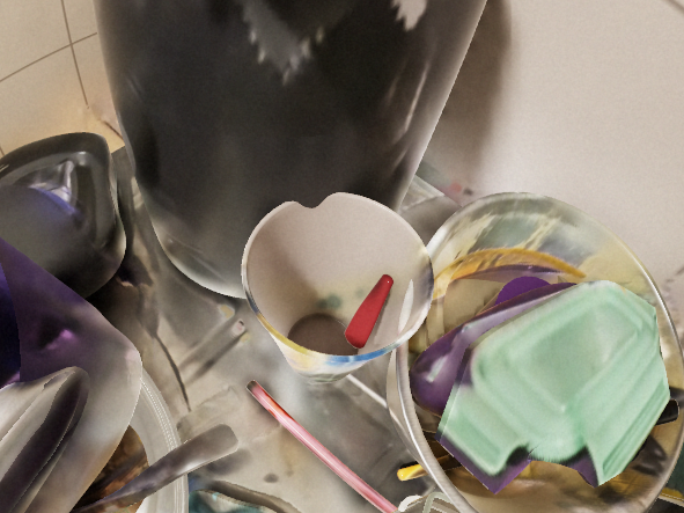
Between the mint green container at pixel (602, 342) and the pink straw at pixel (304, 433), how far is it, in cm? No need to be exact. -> about 19 cm
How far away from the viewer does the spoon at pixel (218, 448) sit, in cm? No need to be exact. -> about 17 cm
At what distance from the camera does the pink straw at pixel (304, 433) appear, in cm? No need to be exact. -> about 22 cm
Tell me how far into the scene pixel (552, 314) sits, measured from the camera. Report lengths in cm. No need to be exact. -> about 19 cm
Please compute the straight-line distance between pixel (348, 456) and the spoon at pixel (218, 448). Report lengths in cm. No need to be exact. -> about 9 cm
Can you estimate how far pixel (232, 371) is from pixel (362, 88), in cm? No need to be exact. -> about 20 cm
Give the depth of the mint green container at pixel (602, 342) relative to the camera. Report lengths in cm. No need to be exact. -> about 19 cm
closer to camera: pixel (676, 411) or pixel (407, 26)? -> pixel (407, 26)
